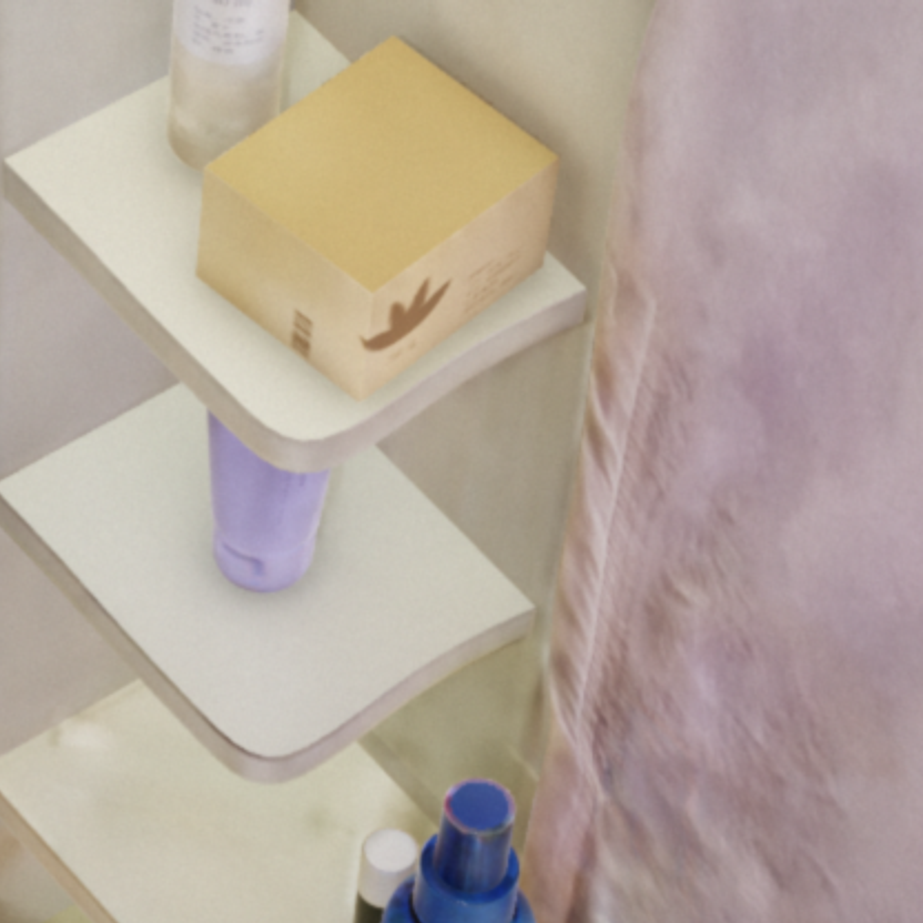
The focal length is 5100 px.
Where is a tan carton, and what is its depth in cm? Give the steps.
Location: (307, 227)
Edge pixels: (244, 313), (505, 117)
Size in the image = √((505 - 244)² + (313 - 117)²) = 326 px
Actual size ≈ 7.9 cm
Depth = focal length · actual size / size in the image = 5100 · 7.9 / 326 = 123.6 cm
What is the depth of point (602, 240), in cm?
123.3
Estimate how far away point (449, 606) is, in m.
1.351
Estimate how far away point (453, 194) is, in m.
1.213
